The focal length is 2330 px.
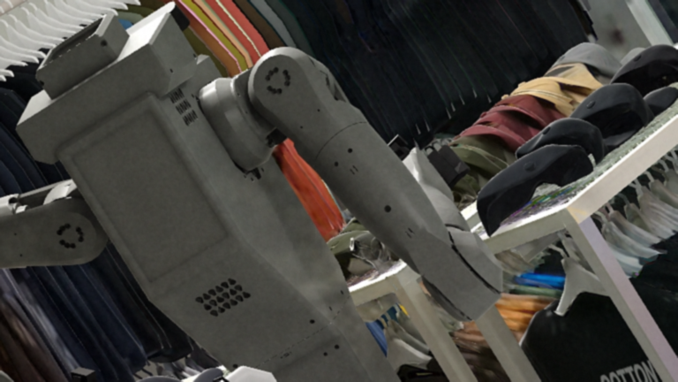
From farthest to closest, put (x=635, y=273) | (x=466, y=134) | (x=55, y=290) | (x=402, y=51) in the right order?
1. (x=402, y=51)
2. (x=55, y=290)
3. (x=466, y=134)
4. (x=635, y=273)

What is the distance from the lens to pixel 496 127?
4.833 meters

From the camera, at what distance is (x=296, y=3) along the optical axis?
5720 mm

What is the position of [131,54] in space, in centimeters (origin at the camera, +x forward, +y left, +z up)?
(353.0, 31.4, 20.7)

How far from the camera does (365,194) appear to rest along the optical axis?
3589 millimetres

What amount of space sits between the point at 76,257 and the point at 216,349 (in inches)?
11.80

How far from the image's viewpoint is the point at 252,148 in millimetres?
3708

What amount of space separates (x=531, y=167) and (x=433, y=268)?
0.537 metres

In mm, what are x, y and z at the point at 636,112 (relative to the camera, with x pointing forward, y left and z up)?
(4160, -531, 140)

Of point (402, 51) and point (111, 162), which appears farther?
point (402, 51)

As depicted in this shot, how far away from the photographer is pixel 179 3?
5.594 m

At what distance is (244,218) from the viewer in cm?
360.0

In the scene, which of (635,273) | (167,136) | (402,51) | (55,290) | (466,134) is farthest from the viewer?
(402,51)

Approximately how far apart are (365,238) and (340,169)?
2.681 ft

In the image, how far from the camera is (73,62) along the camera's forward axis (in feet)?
11.695

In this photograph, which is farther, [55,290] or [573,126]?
[55,290]

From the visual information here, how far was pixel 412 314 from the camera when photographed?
432.4cm

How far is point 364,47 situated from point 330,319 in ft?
7.102

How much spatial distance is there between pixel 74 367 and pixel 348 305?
4.973ft

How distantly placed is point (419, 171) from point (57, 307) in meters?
1.596

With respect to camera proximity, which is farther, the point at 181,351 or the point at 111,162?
the point at 181,351

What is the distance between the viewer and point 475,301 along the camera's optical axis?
3556 mm

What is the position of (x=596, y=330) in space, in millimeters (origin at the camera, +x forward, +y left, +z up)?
(4126, -456, -247)
